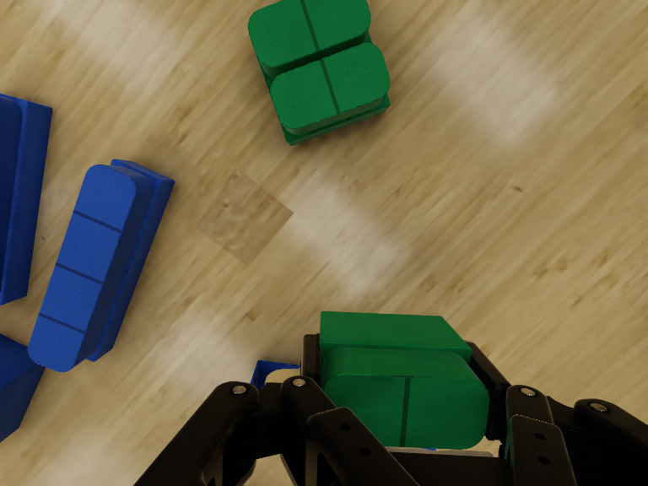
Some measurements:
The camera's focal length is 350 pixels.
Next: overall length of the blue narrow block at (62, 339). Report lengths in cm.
12.9
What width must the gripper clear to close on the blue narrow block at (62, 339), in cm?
4.9
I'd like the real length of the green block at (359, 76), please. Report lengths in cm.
6.0
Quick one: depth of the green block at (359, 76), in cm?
17.7
